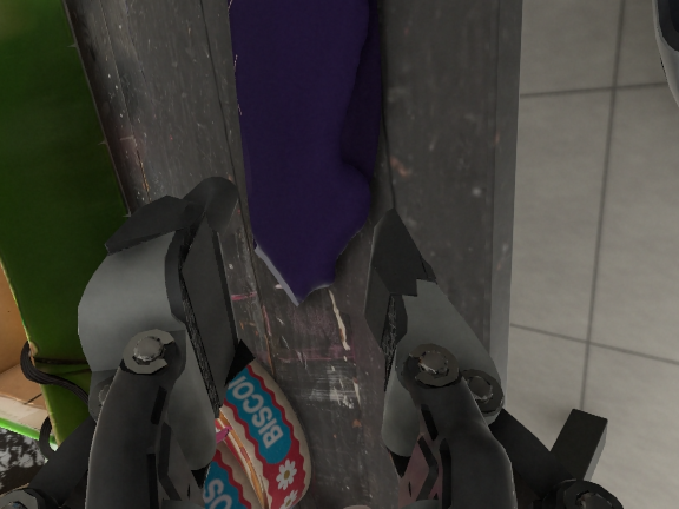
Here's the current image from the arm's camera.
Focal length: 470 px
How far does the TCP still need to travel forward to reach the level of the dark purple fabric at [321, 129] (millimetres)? 87 millimetres from the fingertips.
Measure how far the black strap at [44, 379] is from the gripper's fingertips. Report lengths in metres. Looks like 0.242 metres.
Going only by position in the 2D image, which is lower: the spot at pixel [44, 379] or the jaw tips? The spot at pixel [44, 379] is lower in the 2D image.
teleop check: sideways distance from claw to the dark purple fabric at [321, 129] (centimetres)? 1.0 centimetres right or so.
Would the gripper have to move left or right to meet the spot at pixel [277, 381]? Left.
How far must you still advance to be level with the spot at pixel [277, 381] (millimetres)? I'd say 60 millimetres.
